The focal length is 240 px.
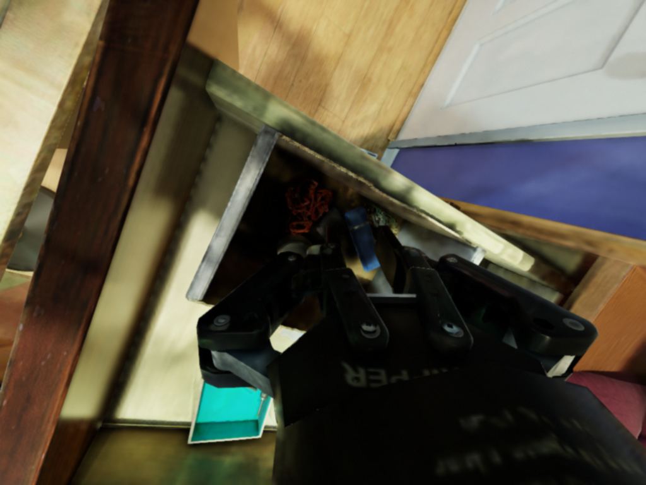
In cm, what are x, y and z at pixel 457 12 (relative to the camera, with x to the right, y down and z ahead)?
(61.9, -105.9, 111.6)

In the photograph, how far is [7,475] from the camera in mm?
86

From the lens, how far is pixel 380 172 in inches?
5.30

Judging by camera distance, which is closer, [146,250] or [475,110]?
[146,250]

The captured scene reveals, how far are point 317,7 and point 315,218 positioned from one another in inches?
47.82

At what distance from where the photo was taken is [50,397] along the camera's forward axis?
0.082m

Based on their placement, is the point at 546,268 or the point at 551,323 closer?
the point at 551,323

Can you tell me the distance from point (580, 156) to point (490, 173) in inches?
7.48

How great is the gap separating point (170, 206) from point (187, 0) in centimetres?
9.1

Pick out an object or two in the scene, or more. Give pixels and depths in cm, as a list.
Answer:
- blue lighter (358, 231): 19.5 cm

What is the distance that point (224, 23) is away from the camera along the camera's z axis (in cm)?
9.2

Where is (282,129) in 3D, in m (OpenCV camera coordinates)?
(-0.019, -0.054, 0.114)

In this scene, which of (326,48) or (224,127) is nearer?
(224,127)

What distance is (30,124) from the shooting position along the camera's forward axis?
1.012 ft

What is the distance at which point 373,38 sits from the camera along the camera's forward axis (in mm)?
1064

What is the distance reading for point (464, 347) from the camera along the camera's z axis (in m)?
0.069

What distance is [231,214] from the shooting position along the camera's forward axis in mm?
104

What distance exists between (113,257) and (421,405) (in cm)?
9.2
